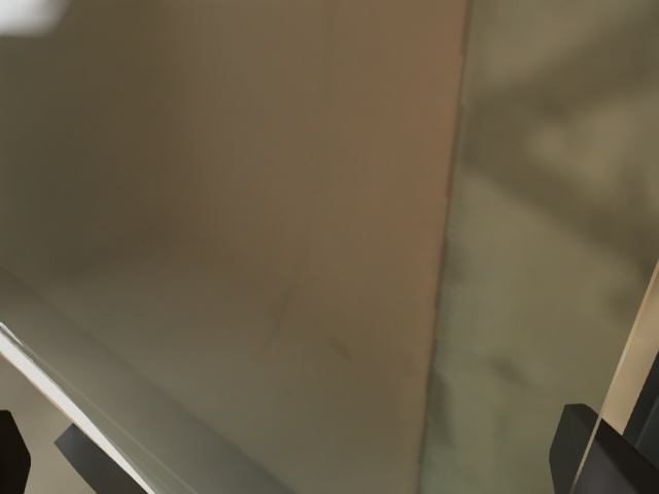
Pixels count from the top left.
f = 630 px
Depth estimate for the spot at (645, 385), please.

0.130 m

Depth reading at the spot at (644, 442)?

0.120 m

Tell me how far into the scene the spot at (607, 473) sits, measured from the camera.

0.082 m

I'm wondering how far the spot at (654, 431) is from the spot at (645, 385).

0.015 m

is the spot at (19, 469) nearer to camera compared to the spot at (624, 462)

nope

